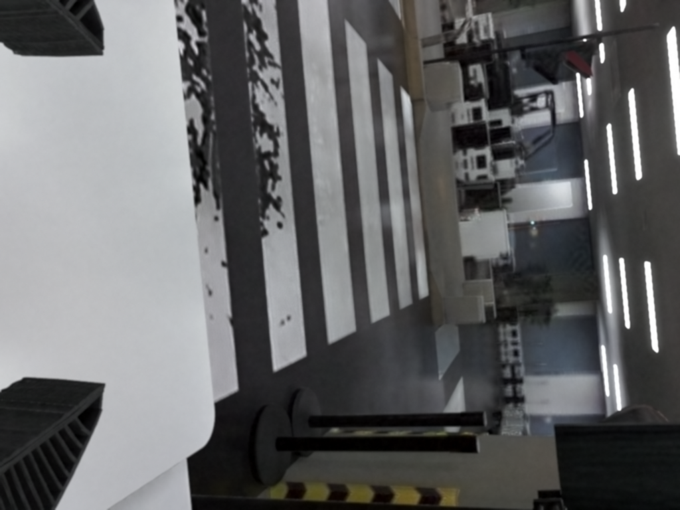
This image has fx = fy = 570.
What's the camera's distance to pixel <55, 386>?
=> about 161mm
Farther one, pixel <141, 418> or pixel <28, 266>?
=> pixel <141, 418>
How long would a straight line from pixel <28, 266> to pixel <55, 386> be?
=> about 380mm
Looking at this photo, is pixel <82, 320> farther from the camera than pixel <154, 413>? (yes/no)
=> no
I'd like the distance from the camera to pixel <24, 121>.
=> about 501mm
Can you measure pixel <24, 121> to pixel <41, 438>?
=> about 449mm
